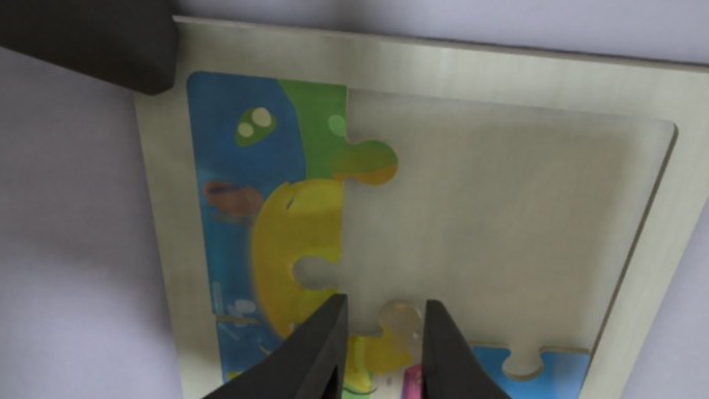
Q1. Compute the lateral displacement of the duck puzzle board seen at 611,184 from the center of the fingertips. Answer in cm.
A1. 4.3 centimeters right

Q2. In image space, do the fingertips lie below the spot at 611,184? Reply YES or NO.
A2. YES

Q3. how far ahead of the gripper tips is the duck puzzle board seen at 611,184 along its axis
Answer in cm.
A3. 0.9 centimeters

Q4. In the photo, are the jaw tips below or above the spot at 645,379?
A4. above

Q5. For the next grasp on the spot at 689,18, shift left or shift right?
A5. right

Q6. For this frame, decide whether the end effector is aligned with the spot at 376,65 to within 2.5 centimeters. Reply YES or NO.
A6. NO

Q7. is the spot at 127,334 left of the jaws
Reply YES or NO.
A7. YES

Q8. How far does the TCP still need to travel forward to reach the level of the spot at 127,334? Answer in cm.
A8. 1.1 centimeters

